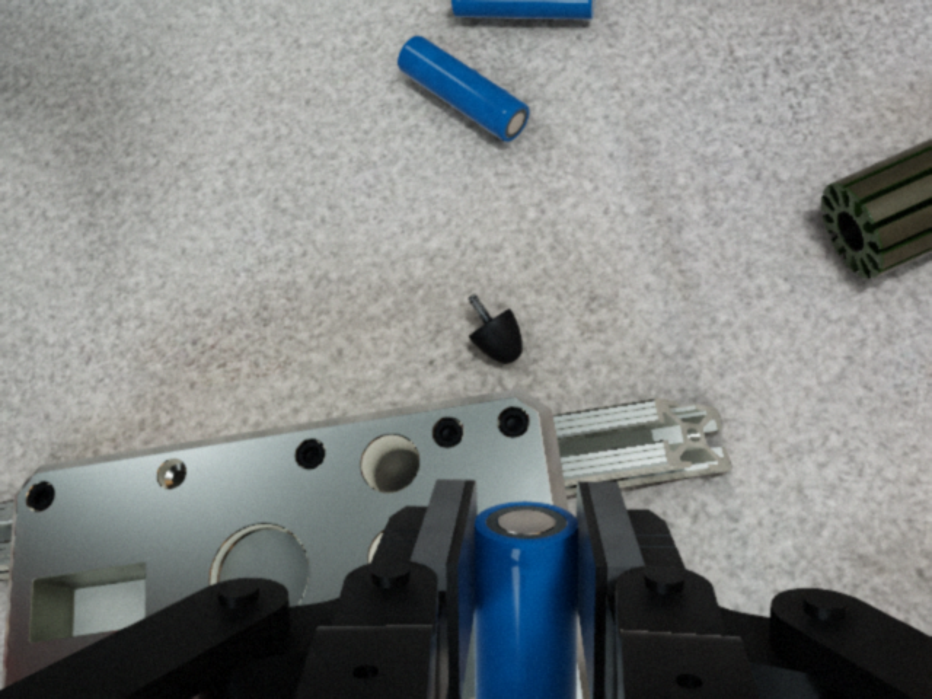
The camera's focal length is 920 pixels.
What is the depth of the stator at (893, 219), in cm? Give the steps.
Actual size ≈ 3.9 cm
Opposite edges: (870, 166), (912, 261)
Apparent size = √((912 - 870)² + (261 - 166)²) = 104 px
Distance = focal length · actual size / apparent size = 920 · 3.9 / 104 = 34.5 cm
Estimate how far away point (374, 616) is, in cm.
10.9
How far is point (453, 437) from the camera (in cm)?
29.7
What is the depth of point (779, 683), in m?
0.106
